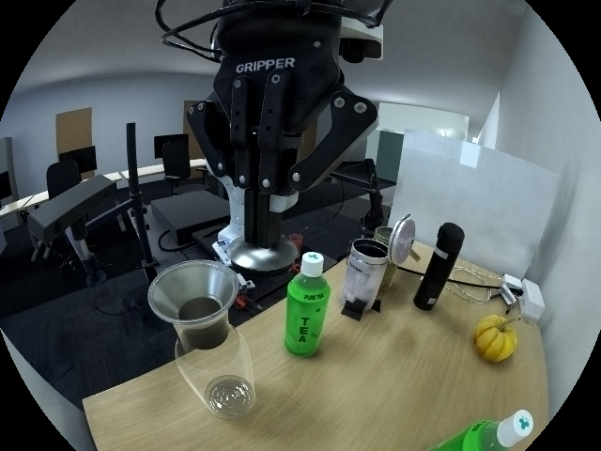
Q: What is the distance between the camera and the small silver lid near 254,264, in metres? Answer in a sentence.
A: Relative to the camera, the small silver lid near 254,264 sits at a depth of 0.132 meters.
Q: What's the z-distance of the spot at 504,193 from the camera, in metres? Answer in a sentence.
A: From the viewpoint of this photo, the spot at 504,193 is 0.576 meters away.
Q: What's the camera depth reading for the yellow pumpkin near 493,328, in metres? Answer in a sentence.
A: The yellow pumpkin near 493,328 lies at roughly 0.316 meters from the camera.
